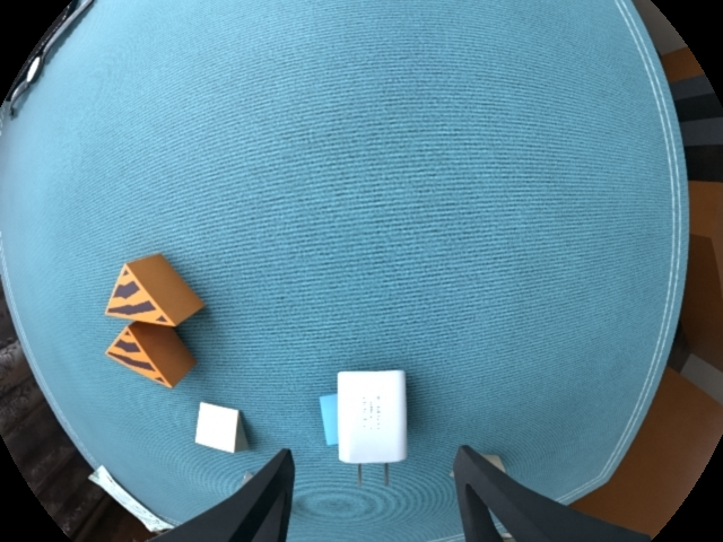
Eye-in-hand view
The z-distance from the camera to the orange striped prism at (138, 351) is 10 centimetres.
The z-distance from the camera to the triangular prism at (218, 422) is 14 centimetres.
The z-distance from the camera to the white charger at (373, 421) is 11 centimetres.
The z-distance from the camera to the spot at (147, 262) is 11 centimetres.
The z-distance from the camera to the spot at (388, 445) is 10 centimetres.
The z-distance from the camera to the spot at (349, 413) is 11 centimetres.
